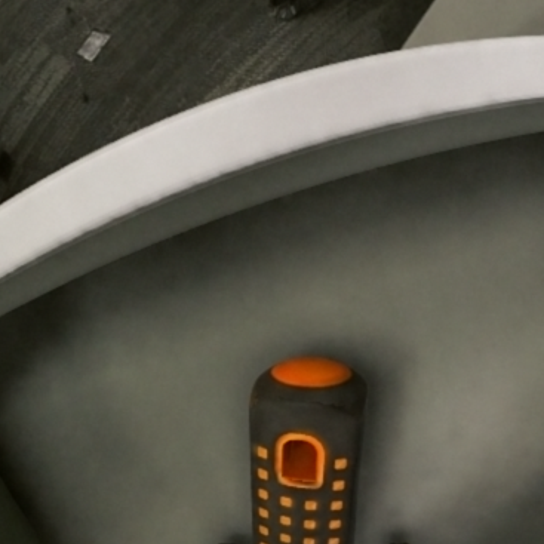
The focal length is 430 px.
Q1. Hey, which is nearer the camera, pixel (362,426) or pixel (320,220)?
A1. pixel (362,426)

Q2. For this image, determine the depth of pixel (42,8). I need it in centimetres. Number only.
A2. 74.3

Q3. Tell me how far into the scene pixel (68,365) sits, measured from the camera. I need it in centimetres. Number only.
A3. 11.7

Q4. Work out how far pixel (300,446) is from the camera's viewpoint. I need it in centimetres. Number only.
A4. 10.5

Q5. How far is it from pixel (42,8) over to pixel (266,73)? I need it in centimetres. Number only.
A5. 55.1

Q6. Need the closer of pixel (42,411) and pixel (266,73) to the camera.
A6. pixel (42,411)

Q7. how far is it pixel (68,365) to pixel (320,220)
I need it in centimetres. Number only.
A7. 8.5

